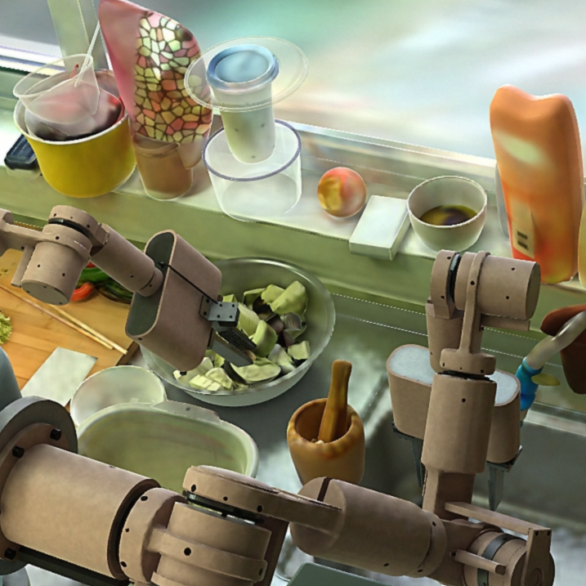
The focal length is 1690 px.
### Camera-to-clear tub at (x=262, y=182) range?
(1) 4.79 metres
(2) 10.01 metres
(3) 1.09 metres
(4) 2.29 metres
4

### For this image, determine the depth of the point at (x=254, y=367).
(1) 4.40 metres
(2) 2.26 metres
2

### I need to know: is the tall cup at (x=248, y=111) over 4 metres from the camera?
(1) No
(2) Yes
1

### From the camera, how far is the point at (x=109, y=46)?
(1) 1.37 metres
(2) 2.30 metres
2

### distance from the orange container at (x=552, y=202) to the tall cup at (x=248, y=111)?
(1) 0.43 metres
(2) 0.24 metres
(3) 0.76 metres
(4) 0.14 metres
1

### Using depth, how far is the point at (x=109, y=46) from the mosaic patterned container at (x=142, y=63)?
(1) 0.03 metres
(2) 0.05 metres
2

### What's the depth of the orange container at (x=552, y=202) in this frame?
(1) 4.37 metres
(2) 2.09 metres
2

